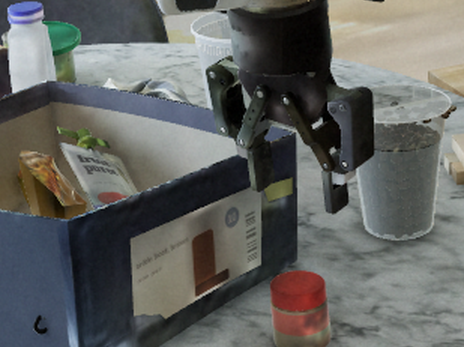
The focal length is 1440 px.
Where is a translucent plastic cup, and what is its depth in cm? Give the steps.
Pixel: (397, 107)
Endpoints: (389, 238), (415, 85)
Span in pixels = √((415 - 389)² + (238 - 85)²) = 155 px
Real span ≈ 14.3 cm
Distance from the camera = focal length × real span / span in pixels = 1440 × 14.3 / 155 = 132.9 cm
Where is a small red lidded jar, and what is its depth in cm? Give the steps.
Pixel: (302, 325)
Endpoints: (273, 328), (330, 324)
Span in pixels = √((330 - 273)² + (328 - 324)²) = 57 px
Real span ≈ 4.4 cm
Distance from the camera = focal length × real span / span in pixels = 1440 × 4.4 / 57 = 111.2 cm
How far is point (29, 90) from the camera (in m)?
1.407
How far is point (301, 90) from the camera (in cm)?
105.6
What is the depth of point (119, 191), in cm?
131.7
